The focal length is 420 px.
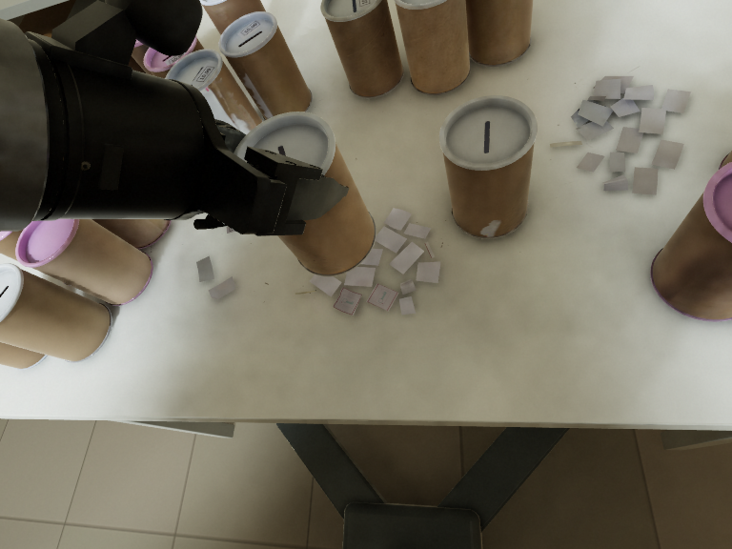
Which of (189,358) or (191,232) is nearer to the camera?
(189,358)

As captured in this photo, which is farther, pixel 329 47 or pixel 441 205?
pixel 329 47

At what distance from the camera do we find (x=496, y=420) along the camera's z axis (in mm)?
330

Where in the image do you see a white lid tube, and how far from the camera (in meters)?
(264, 81), 0.486 meters

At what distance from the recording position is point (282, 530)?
3.438 feet

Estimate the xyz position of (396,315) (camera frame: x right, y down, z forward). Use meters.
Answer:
(0.029, 0.039, 0.390)

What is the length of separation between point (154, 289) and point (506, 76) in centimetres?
47.3

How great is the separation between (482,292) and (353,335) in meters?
0.125

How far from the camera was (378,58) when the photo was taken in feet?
1.563

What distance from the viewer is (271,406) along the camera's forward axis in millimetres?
385

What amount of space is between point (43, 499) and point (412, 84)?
1.574 metres

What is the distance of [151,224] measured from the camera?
1.640ft

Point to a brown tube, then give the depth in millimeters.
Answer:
(91, 249), 423 millimeters

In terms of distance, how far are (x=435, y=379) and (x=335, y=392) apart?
3.51 inches

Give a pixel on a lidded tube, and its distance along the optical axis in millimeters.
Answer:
(447,67), 462 millimeters

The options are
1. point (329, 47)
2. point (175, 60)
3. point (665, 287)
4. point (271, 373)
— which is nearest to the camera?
point (665, 287)

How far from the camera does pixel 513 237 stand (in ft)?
1.284

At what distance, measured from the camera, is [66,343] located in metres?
0.436

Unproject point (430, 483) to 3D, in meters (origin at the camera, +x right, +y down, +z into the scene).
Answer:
(0.154, 0.501, 1.003)

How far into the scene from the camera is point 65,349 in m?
0.441
